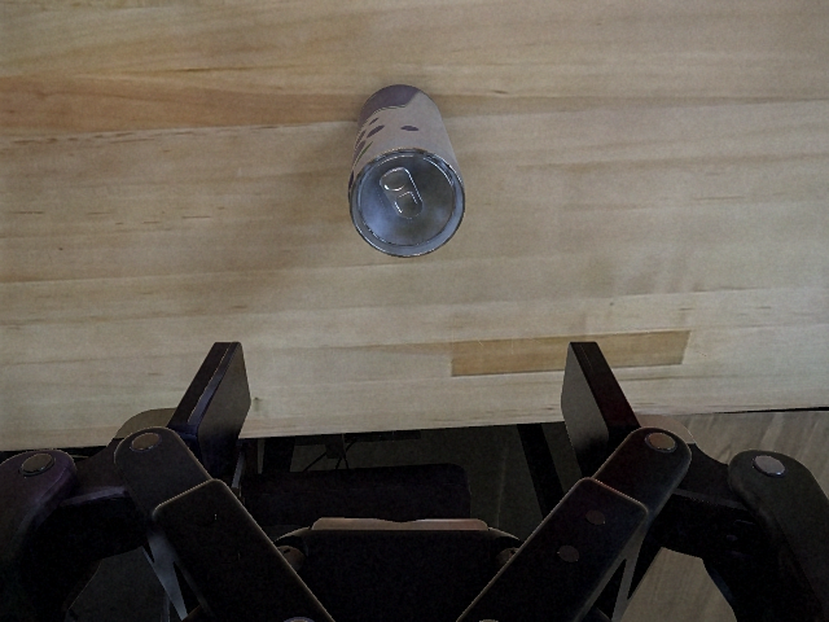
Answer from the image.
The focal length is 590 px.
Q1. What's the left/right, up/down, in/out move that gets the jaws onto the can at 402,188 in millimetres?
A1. 3 millimeters to the left, 16 millimeters up, 103 millimeters forward

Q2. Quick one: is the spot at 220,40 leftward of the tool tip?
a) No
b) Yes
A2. b

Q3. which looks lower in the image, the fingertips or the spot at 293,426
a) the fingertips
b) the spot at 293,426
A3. b

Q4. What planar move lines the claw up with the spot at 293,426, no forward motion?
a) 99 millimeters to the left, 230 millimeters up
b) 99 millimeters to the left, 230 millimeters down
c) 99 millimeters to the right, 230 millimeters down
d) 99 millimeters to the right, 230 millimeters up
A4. b

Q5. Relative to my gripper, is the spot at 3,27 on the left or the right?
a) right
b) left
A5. b

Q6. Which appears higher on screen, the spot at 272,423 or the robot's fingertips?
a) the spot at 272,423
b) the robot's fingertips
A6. b

